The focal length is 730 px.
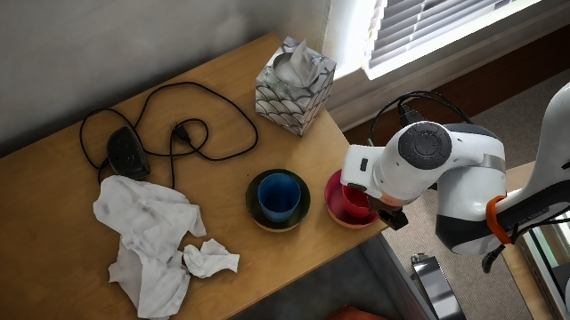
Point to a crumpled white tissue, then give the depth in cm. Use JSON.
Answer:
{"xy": [205, 267], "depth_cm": 130.8}

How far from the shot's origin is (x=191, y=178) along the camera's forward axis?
1.397 meters

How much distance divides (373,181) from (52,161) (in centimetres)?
65.4

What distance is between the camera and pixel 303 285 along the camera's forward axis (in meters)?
1.549

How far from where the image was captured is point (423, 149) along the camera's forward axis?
0.977 m

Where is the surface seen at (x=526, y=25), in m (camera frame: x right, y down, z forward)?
(0.762, -0.425, 2.287)

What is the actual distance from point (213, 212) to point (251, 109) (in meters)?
0.230

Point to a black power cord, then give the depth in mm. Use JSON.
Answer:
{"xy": [182, 136], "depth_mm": 1411}

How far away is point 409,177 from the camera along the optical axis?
0.997 meters

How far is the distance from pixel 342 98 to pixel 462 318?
69.5 cm

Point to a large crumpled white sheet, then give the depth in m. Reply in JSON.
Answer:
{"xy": [140, 252], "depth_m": 1.280}

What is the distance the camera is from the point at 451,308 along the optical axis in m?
1.947

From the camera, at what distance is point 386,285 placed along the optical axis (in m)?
1.533

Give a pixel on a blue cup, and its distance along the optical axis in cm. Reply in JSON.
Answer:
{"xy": [279, 188], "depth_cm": 136.2}

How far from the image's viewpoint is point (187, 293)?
4.286 feet

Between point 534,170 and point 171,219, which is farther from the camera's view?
point 171,219

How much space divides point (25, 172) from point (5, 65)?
0.808 feet

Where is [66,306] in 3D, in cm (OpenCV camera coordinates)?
(-38.8, 26.0, 128.8)

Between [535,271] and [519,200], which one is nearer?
[519,200]

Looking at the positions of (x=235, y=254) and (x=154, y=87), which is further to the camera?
(x=154, y=87)

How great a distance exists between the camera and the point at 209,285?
1314 mm
